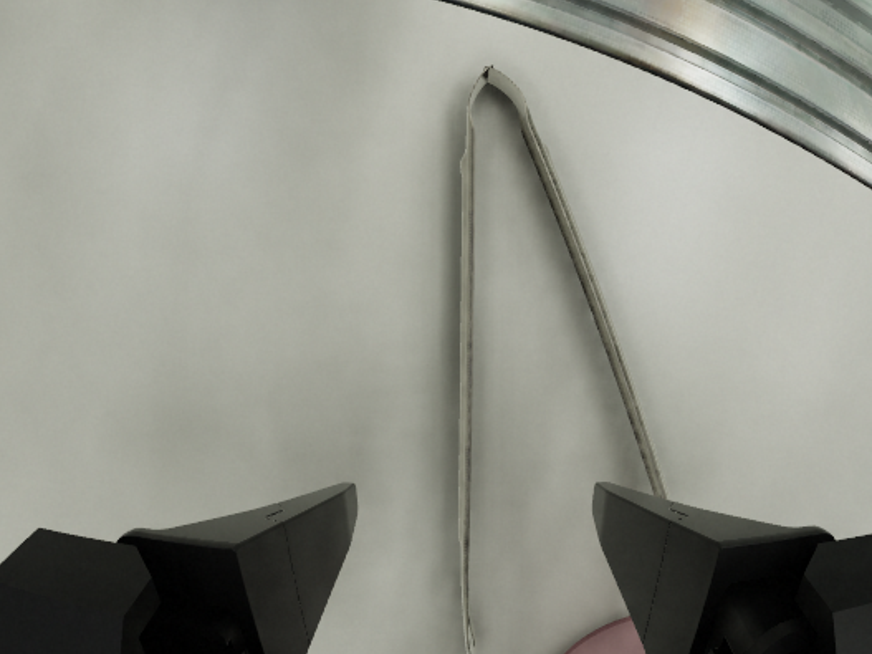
The off-center distance of the spot at [186, 452] from the gripper centerline is 5 in to the left.
Relative to the camera, the spot at [186, 452] sits at a depth of 9 in.
